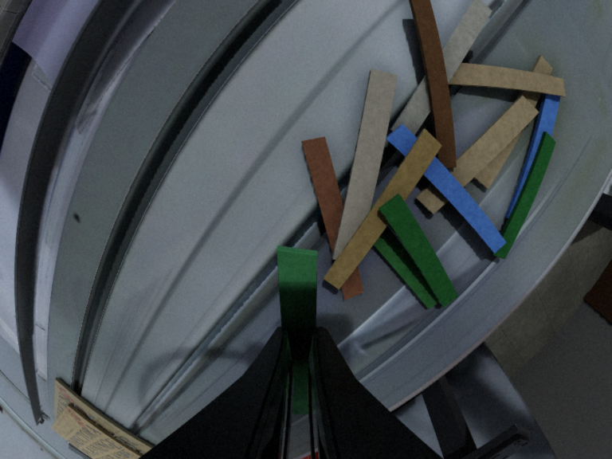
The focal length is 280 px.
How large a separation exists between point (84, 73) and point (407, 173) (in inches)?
7.05

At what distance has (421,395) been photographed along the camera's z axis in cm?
83.8

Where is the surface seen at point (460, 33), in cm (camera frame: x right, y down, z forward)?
(7.2, -9.0, 9.3)

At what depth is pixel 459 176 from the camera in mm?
120

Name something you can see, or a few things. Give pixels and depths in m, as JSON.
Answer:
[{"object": "pale grey bar", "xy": [471, 20], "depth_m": 0.089}, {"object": "green bar", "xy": [419, 249], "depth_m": 0.125}, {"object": "brown bar", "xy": [429, 53], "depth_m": 0.097}, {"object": "blue bar", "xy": [480, 220], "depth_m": 0.122}, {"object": "golden tan bar", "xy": [417, 155], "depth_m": 0.111}]

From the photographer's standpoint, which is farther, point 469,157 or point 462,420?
point 462,420

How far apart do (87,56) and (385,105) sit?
15.7cm

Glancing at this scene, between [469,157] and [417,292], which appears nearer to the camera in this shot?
[469,157]

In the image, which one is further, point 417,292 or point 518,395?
point 518,395

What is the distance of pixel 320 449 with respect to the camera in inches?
2.57

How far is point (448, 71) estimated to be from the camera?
0.102 meters

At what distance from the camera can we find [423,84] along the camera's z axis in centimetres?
10.6

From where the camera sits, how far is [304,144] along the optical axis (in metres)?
0.119

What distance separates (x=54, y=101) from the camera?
0.096m

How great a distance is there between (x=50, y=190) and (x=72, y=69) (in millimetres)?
89

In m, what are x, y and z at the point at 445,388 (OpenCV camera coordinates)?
(0.252, 0.287, 0.405)

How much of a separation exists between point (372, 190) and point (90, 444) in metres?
0.505

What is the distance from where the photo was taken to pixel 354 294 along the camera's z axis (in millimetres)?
144
